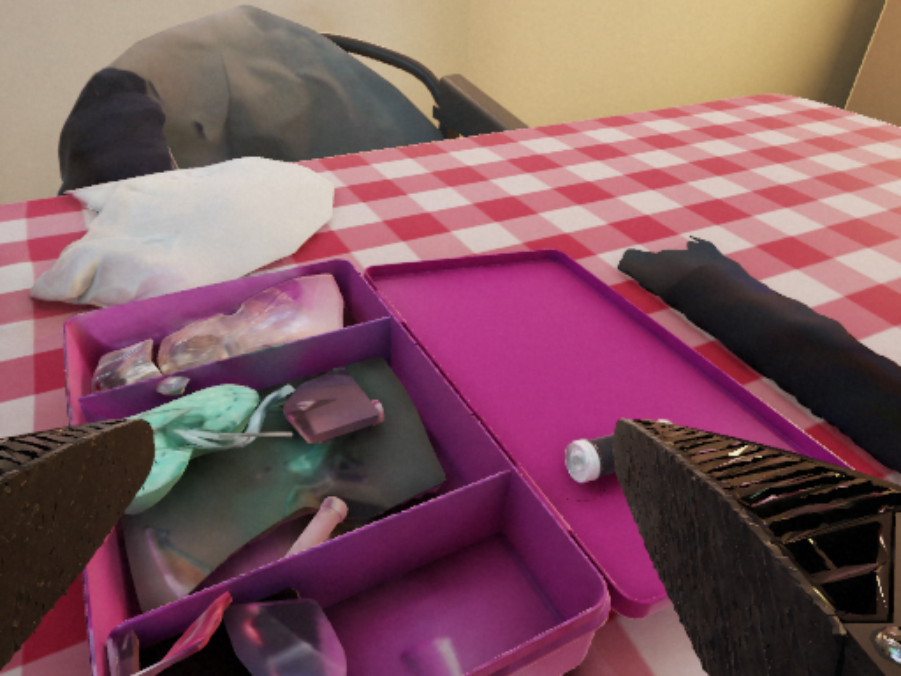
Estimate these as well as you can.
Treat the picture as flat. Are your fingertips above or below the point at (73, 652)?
Above.
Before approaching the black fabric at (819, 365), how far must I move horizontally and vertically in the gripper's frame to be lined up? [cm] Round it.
Right 24 centimeters, then down 7 centimeters.
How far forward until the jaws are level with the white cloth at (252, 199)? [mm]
412 millimeters.
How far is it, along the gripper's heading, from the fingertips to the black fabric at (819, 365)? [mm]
235 millimeters.
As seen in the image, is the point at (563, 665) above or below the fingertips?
Below.
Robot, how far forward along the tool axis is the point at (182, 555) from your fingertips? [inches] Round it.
4 inches.
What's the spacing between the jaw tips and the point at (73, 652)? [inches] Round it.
8 inches.
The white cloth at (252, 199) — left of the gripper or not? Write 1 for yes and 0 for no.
1
